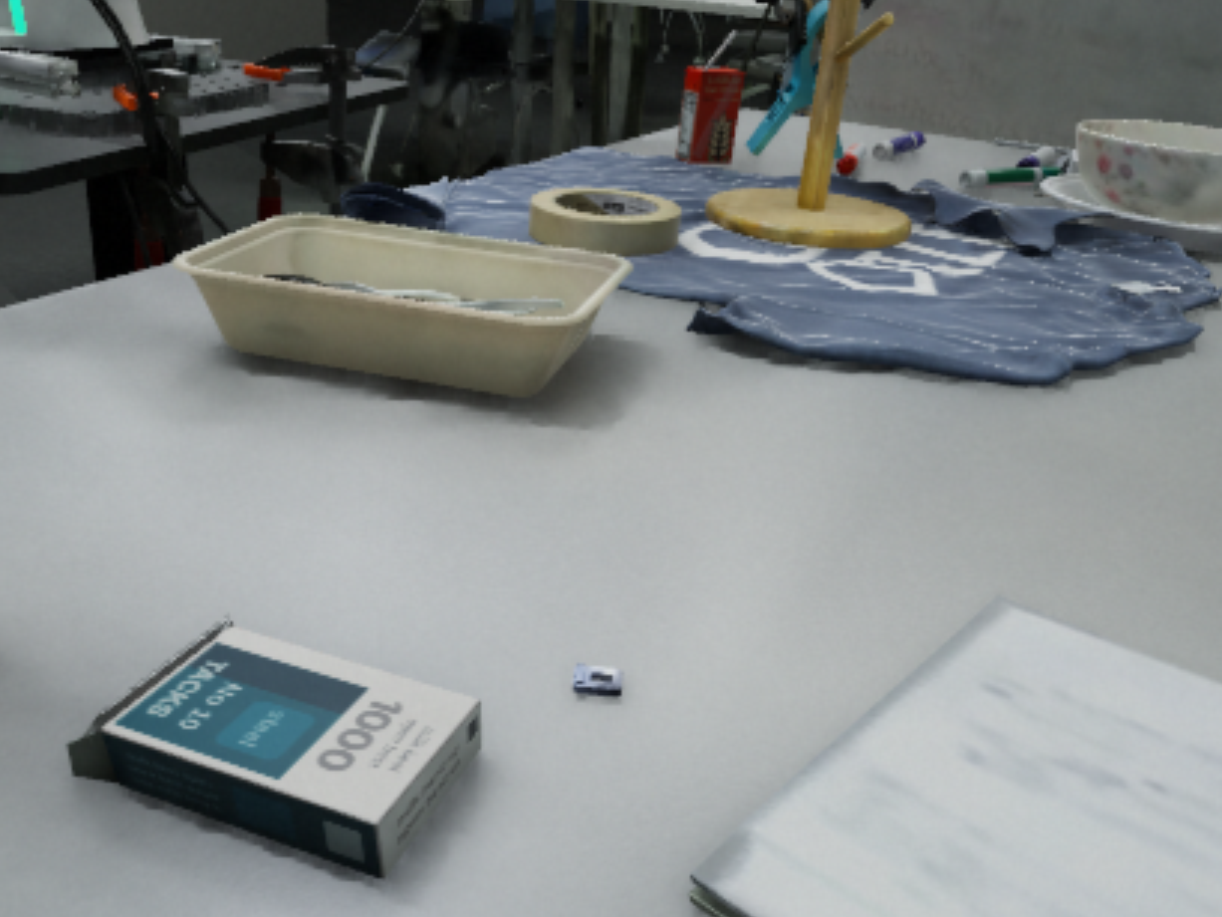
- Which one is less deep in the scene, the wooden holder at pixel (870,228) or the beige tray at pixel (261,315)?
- The beige tray
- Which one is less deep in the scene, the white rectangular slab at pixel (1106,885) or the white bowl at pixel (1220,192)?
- The white rectangular slab
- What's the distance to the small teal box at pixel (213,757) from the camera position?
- 32.4 centimeters
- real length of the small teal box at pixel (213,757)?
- 9.8 centimeters
